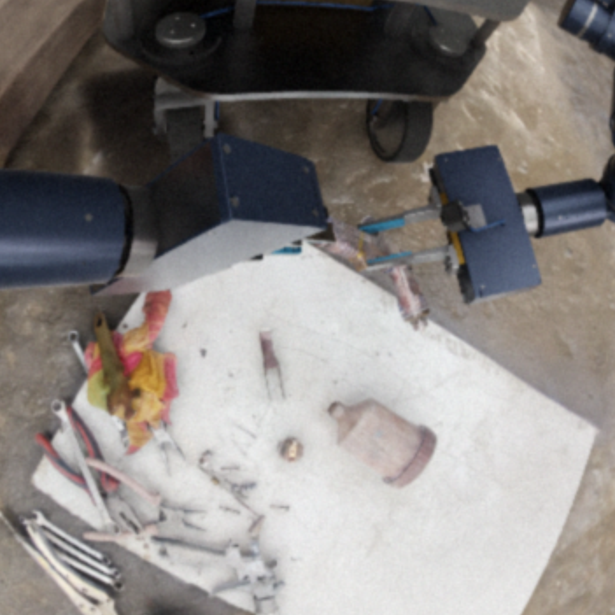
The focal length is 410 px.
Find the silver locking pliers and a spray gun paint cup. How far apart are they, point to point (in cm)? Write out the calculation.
Silver locking pliers: at (37, 547), depth ≈ 38.8 cm
Spray gun paint cup: at (368, 445), depth ≈ 49.2 cm
Offset across the image ≈ 49.1 cm
Depth offset = 49.2 − 38.8 = 10.4 cm
Distance = √(offset across the image² + depth offset²) = √(49.1² + 10.4²) = 50.2 cm
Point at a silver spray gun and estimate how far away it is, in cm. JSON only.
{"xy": [263, 577], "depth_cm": 46.3}
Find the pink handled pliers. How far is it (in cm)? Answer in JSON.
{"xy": [146, 493], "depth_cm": 45.1}
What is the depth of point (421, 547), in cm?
54.6
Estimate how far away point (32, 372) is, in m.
0.465
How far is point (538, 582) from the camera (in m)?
0.579
